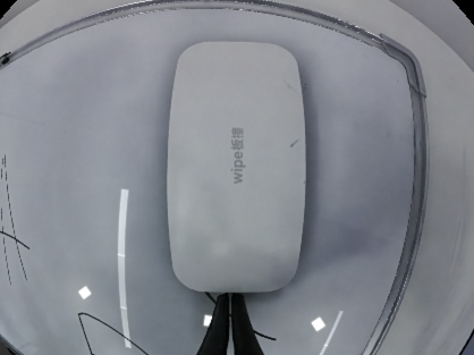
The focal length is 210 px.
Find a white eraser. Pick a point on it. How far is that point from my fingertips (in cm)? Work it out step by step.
Where the fingertips would meet: pixel (232, 303), depth ~ 10.7 cm
White eraser: pixel (222, 121), depth ~ 8.0 cm
Forward = object depth - fingertip depth = 8.0 - 10.7 = -2.7 cm
Right of the fingertips ~ -0.3 cm
Down from the fingertips ~ -8.9 cm
Total distance = sqrt(forward**2 + right**2 + down**2) = sqrt((-2.7)**2 + (-0.3)**2 + (-8.9)**2) = 9.3 cm
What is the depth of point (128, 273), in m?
0.117
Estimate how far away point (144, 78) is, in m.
0.105
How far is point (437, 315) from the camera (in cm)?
14.8
